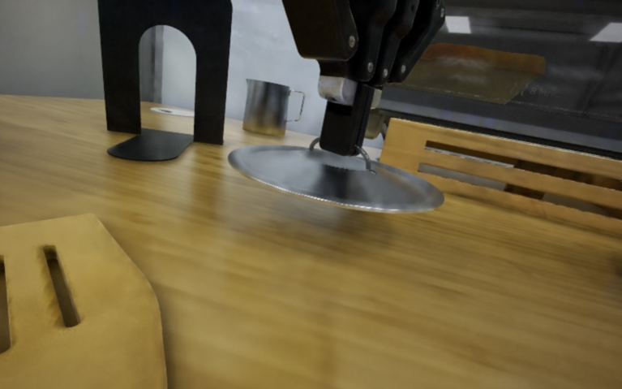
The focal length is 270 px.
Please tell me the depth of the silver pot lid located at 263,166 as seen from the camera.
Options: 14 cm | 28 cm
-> 14 cm
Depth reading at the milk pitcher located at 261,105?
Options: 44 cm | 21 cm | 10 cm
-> 44 cm
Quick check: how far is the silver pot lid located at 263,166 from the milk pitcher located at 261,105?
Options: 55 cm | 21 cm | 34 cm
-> 34 cm
